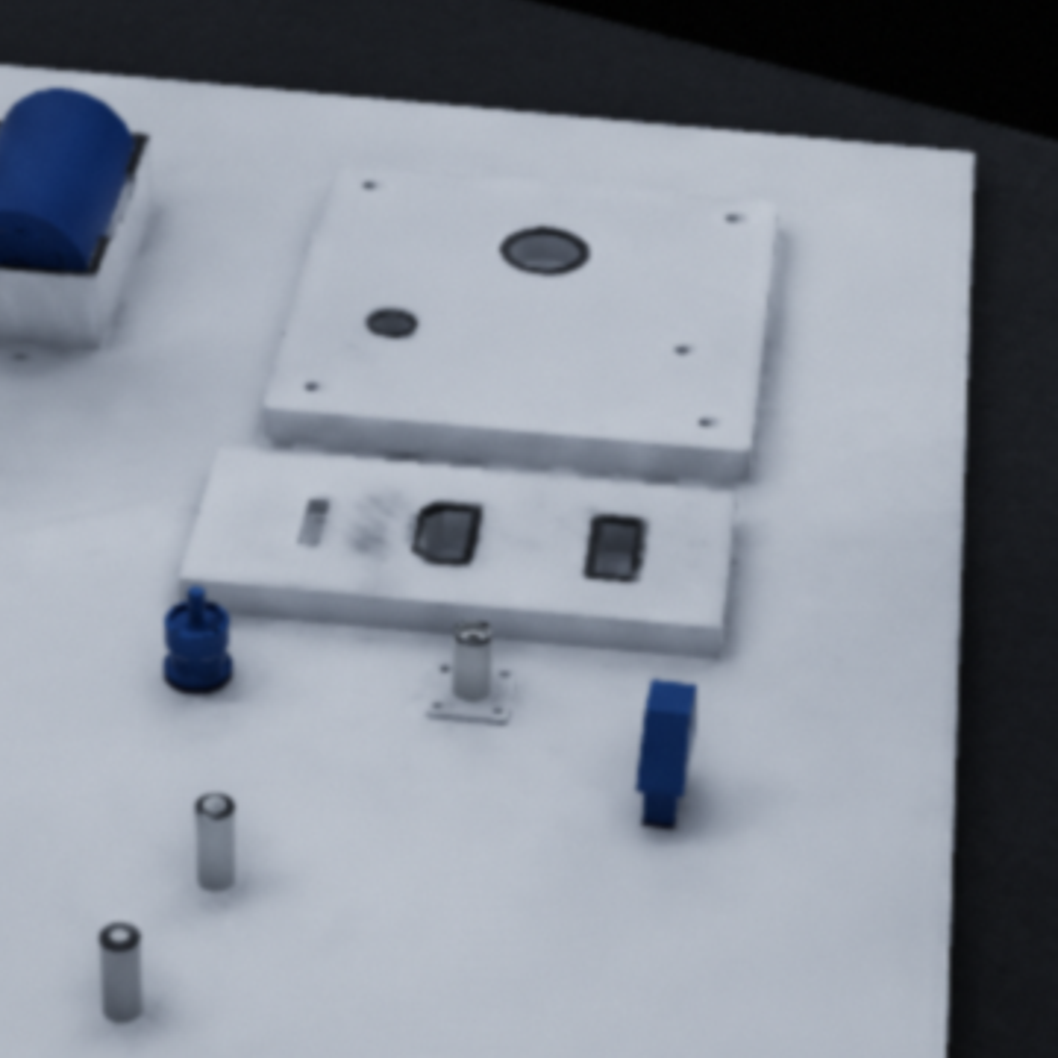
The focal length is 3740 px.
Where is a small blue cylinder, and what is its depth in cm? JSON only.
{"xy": [204, 642], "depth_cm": 76.5}
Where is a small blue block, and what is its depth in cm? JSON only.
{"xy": [665, 768], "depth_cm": 73.9}
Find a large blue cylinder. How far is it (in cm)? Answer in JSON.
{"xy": [22, 201], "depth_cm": 85.8}
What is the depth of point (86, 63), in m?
0.992
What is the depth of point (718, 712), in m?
0.779
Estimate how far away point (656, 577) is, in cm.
80.1
